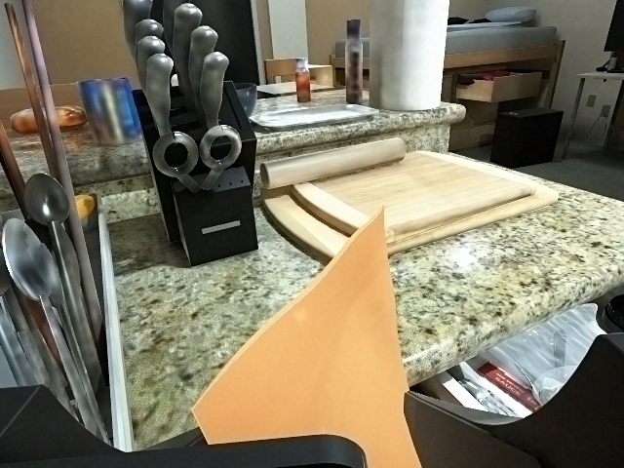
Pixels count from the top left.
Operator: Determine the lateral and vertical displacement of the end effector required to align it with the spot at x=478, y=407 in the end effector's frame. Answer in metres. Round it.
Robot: right 0.17 metres / down 0.19 metres
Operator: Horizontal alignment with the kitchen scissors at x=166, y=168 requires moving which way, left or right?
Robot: left
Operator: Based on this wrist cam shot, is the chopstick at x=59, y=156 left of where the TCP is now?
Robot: yes
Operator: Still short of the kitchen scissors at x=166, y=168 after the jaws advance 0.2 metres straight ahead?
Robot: yes
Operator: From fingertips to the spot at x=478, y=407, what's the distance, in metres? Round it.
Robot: approx. 0.30 metres
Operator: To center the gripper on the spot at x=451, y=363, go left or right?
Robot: right
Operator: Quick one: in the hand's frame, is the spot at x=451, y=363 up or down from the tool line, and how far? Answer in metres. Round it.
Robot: down 0.15 metres
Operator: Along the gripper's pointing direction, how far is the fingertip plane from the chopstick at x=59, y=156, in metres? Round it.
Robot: approx. 0.17 metres
